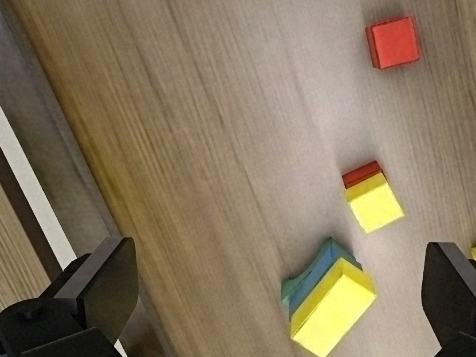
How close are the fingertips to the yellow cube at (365,203), distance-wise? Give it in inches. No need to be exact. 8 in, roughly.
Sideways adjustment for the red cube at (396,34)? Give it in inches. No need to be exact. Estimate: 3 in to the right.
The blue bar at (329,262): how do the jaws need to move on all three axes to get there? Give it in inches. No need to be exact. 1 in to the right, 4 in down and 7 in forward in the hand's frame.
How big is the sideways gap from the hand to the spot at (29,104), and which way? Give it in inches. No need to be exact. From here, 8 in to the left.
For this frame, decide whether the end effector is aligned with the spot at (372,90) to within 1.2 in. Answer yes or no. No
Robot hand: nearer to the yellow bar at (333,297) or to the spot at (373,132)? The yellow bar at (333,297) sits closer.
